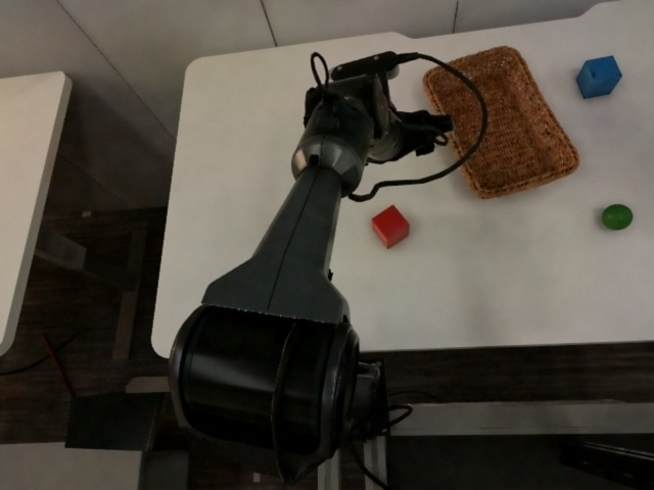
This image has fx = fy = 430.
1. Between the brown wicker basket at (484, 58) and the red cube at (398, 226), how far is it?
38.2 cm
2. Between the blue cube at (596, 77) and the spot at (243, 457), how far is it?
87.2 cm
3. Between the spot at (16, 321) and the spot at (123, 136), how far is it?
67.1 cm
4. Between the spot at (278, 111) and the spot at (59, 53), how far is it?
55.5 cm
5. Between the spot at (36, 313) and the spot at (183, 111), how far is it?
124.4 cm
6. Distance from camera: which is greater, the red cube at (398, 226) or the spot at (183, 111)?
The spot at (183, 111)
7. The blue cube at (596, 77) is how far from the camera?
78.1 cm
